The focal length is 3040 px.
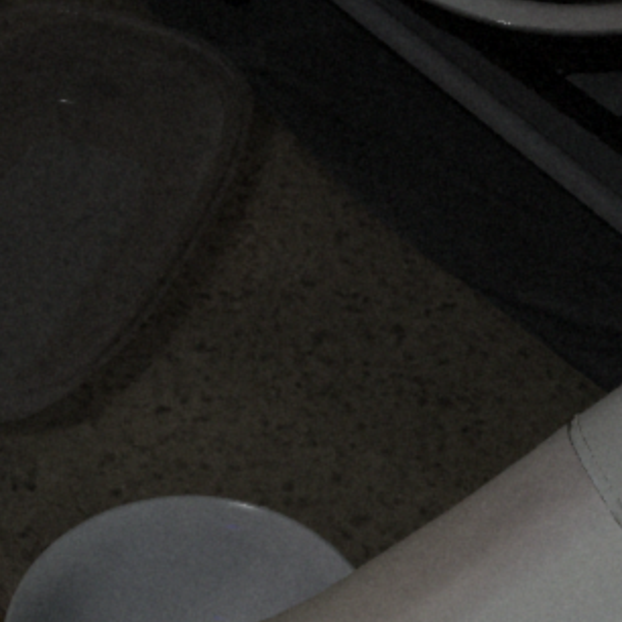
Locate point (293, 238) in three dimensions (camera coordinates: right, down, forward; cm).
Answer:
(-0.8, -3.4, 141.7)

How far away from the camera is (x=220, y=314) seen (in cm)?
138.1

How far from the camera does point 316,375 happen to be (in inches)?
53.54

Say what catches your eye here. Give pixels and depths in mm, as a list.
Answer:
- clear plastic container (41,269): 1389 mm

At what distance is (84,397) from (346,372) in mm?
118

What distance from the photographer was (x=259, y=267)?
4.602ft

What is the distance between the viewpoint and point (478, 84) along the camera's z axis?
55.74 inches

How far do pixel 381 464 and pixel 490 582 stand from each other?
26.64 inches

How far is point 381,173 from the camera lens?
144.2cm

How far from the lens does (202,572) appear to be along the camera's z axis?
123.3cm

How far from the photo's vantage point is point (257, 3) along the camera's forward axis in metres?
1.517

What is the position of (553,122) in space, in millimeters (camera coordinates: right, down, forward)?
(115, -89, 1433)

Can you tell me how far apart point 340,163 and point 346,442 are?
170 mm

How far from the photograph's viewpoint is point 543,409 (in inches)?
53.35

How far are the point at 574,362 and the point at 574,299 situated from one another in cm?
3.0
